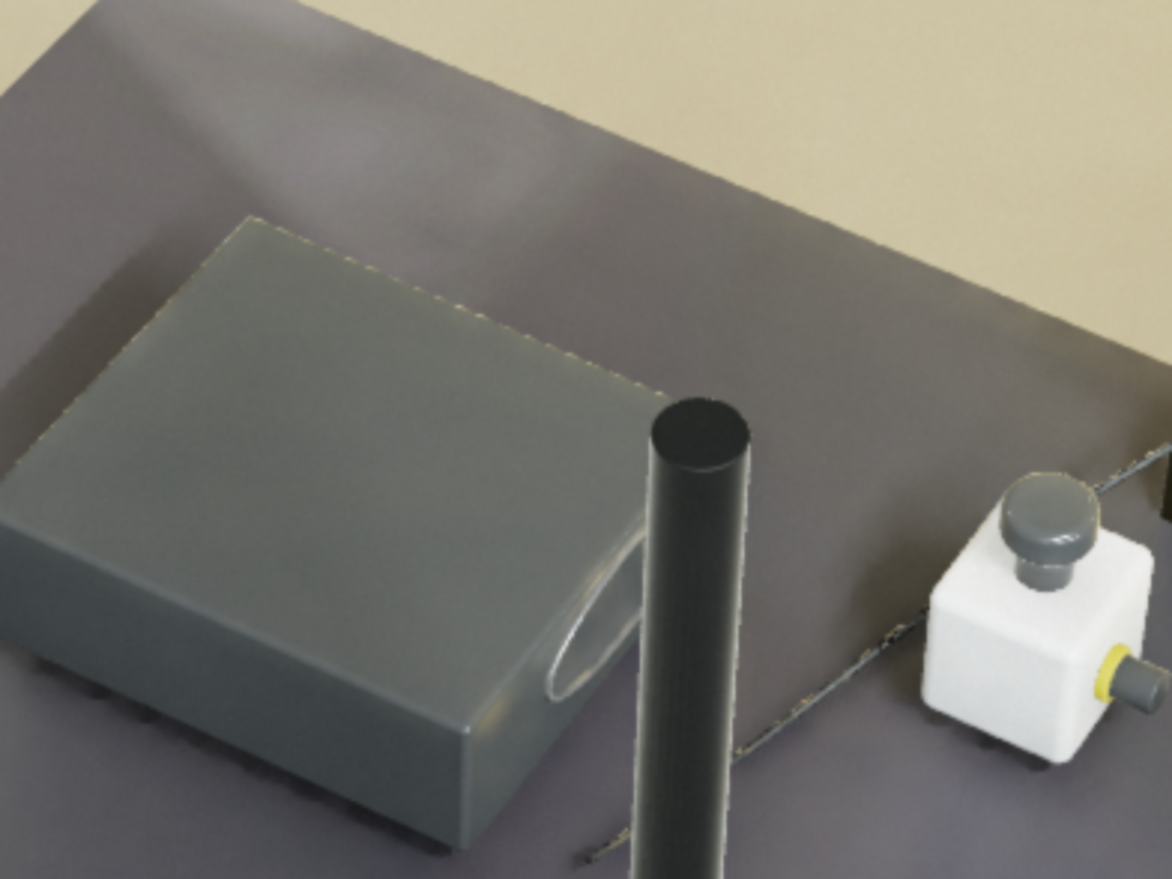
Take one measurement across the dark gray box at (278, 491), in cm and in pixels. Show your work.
Real size ≈ 25.5 cm
Edges: (78, 398), (624, 652)
Size in the image = sqrt((624 - 78)^2 + (652 - 398)^2) = 602 px
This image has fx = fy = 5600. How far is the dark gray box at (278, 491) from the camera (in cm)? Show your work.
Depth = focal length * real size / size in the image = 5600 * 25.5 / 602 = 237.2 cm
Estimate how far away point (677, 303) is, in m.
2.571
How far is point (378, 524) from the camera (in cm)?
233.2
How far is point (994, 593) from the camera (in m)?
2.341
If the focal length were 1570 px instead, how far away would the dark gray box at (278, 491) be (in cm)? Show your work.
Depth = focal length * real size / size in the image = 1570 * 25.5 / 602 = 66.5 cm
